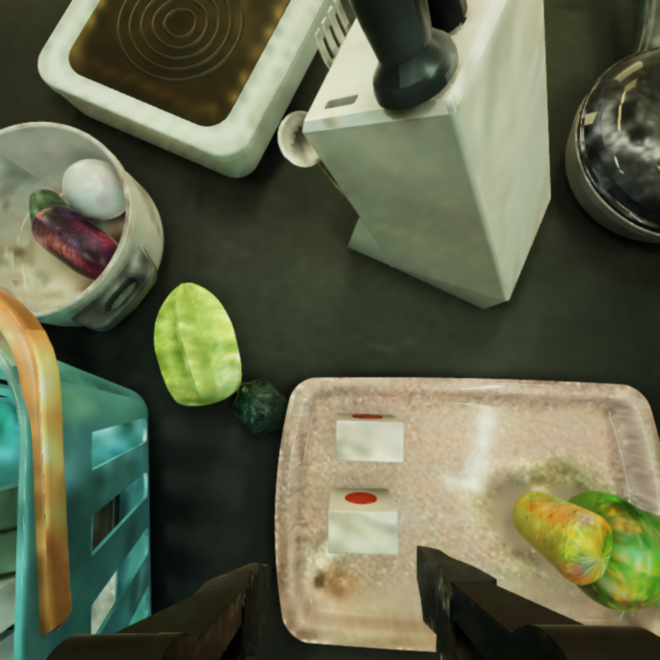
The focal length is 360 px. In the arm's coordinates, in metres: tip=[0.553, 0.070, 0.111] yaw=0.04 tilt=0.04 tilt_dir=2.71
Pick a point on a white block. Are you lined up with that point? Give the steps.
White block: pixel (363, 532)
Spot straight below the gripper: (341, 516)
Gap right in the picture: about 0.011 m
Gap up in the picture: about -0.007 m
Picture right, in the arm's axes = (cos(yaw), sin(yaw)) = (cos(0.04), sin(0.04)) = (0.999, 0.040)
Picture up, in the arm's axes = (-sin(yaw), cos(yaw)) = (-0.040, 0.999)
Move = gap right * picture right + gap up * picture up = 0.011 * (0.999, 0.040) + (-0.007) * (-0.040, 0.999) = (0.011, -0.007) m
Goal = tip + move = (0.553, 0.070) + (0.011, -0.007) = (0.564, 0.063) m
Distance to move = sqrt(0.011^2 + (-0.007)^2) = 0.013 m
Lined up (within 0.02 m)? 0.013 < 0.02, so yes
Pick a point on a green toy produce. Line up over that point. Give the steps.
Green toy produce: pixel (195, 381)
Spot straight below the gripper: (341, 516)
Gap right in the picture: about -0.077 m
Gap up in the picture: about 0.067 m
Picture right, in the arm's axes = (cos(yaw), sin(yaw)) = (cos(0.04), sin(0.04)) = (0.999, 0.040)
Picture up, in the arm's axes = (-sin(yaw), cos(yaw)) = (-0.040, 0.999)
Move = gap right * picture right + gap up * picture up = -0.077 * (0.999, 0.040) + 0.067 * (-0.040, 0.999) = (-0.080, 0.064) m
Goal = tip + move = (0.553, 0.070) + (-0.080, 0.064) = (0.473, 0.134) m
Distance to move = sqrt((-0.080)^2 + 0.064^2) = 0.102 m
Lined up before the move (within 0.02 m)? 0.102 >= 0.02, so no
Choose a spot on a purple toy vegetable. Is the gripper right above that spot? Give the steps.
Purple toy vegetable: pixel (87, 253)
Spot straight below the gripper: (341, 516)
Gap right in the picture: about -0.148 m
Gap up in the picture: about 0.141 m
Picture right, in the arm's axes = (cos(yaw), sin(yaw)) = (cos(0.04), sin(0.04)) = (0.999, 0.040)
Picture up, in the arm's axes = (-sin(yaw), cos(yaw)) = (-0.040, 0.999)
Move = gap right * picture right + gap up * picture up = -0.148 * (0.999, 0.040) + 0.141 * (-0.040, 0.999) = (-0.153, 0.135) m
Goal = tip + move = (0.553, 0.070) + (-0.153, 0.135) = (0.400, 0.205) m
Distance to move = sqrt((-0.153)^2 + 0.135^2) = 0.204 m
Lined up (within 0.02 m)? 0.204 >= 0.02, so no
